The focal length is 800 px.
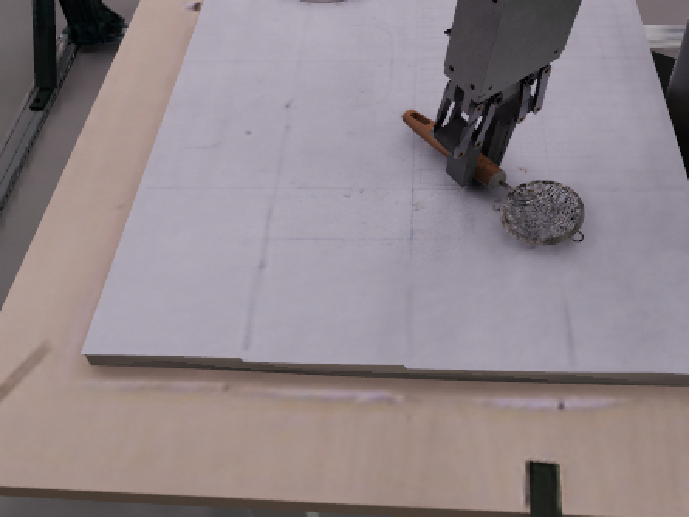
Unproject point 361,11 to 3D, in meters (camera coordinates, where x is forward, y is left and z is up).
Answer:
(0.922, -0.020, 0.282)

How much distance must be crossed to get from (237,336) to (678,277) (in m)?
0.353

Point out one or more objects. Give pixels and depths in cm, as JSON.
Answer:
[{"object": "mesh strainer", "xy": [488, 178], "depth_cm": 69.7}]

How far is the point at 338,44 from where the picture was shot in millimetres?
882

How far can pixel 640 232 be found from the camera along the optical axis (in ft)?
2.199

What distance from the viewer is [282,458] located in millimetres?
574

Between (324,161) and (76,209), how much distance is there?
0.781 ft

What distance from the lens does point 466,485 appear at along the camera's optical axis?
1.809 ft

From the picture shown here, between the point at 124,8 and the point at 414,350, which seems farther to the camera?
the point at 124,8

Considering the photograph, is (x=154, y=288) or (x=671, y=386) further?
(x=154, y=288)

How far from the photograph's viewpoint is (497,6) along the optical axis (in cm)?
52.5

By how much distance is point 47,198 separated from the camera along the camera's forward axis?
5.520ft

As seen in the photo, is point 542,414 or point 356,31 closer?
point 542,414

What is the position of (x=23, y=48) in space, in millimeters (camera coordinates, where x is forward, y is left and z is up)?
(2064, 817, 534)

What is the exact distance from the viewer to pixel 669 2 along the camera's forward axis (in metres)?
2.016

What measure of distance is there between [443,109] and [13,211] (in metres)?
1.279

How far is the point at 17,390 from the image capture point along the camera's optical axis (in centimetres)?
62.9

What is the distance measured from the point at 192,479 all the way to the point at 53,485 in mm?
100
